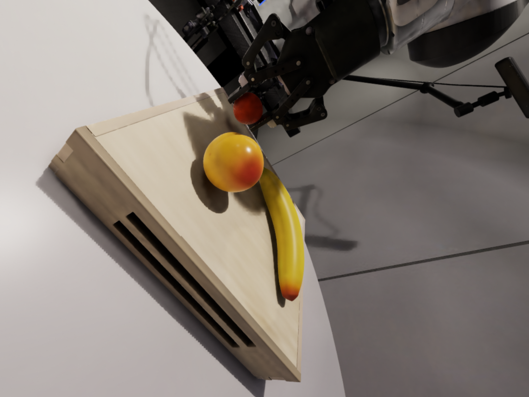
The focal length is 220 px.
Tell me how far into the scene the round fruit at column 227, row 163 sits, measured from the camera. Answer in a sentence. The distance from the camera to the round fruit at column 227, row 163 comes out to 18.9 cm.
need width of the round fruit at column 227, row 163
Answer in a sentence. To grasp the round fruit at column 227, row 163, the gripper must open about 5.7 cm.
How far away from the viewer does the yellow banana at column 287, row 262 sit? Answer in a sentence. The distance between the lens and the yellow banana at column 287, row 262 is 25.7 cm.
